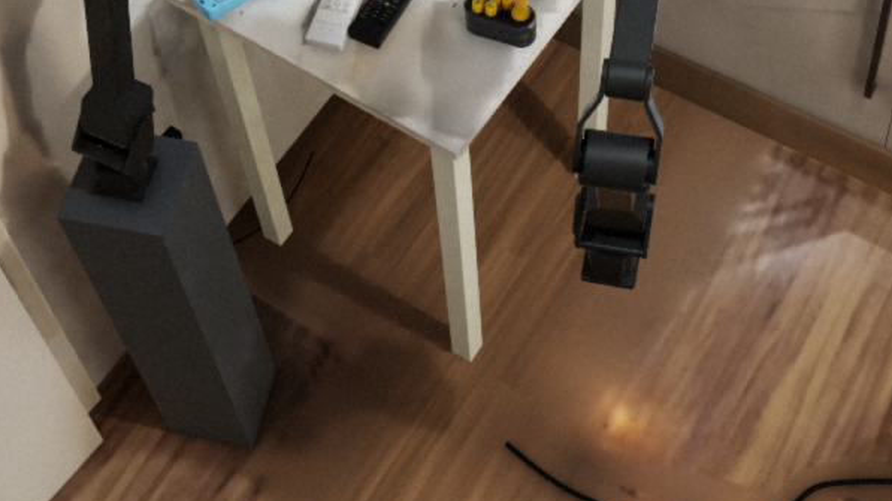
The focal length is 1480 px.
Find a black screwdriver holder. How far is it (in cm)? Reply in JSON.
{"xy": [502, 18], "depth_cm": 194.3}
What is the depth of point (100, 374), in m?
2.487
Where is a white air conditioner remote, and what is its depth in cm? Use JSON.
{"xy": [329, 29], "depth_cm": 198.0}
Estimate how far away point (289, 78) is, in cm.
262.4
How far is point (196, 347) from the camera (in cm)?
210.5
